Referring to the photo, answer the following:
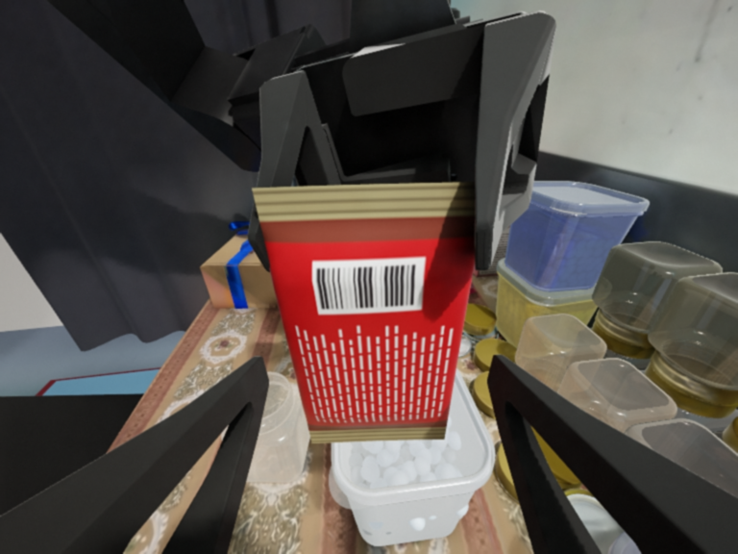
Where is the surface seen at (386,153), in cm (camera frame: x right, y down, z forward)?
(0.9, -6.4, 15.7)

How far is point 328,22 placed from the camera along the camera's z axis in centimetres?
68.0

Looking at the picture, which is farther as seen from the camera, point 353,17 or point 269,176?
point 353,17

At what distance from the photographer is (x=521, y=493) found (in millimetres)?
86

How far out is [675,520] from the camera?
43 mm

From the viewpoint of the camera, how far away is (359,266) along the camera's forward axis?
87 mm

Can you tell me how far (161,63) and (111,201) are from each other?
28.69 inches

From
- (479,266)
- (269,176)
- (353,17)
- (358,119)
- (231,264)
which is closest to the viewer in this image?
(479,266)

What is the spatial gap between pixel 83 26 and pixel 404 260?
383 millimetres

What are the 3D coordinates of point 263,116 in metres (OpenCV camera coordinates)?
(-0.038, -0.058, 0.110)

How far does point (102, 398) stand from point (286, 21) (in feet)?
2.672

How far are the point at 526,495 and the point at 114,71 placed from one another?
3.309 ft

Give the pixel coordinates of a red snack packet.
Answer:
(380, 303)

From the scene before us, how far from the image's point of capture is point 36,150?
2.397 feet

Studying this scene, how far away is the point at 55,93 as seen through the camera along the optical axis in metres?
0.701

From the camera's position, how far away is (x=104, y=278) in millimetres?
926

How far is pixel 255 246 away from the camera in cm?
8.7

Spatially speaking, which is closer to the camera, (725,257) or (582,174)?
(725,257)
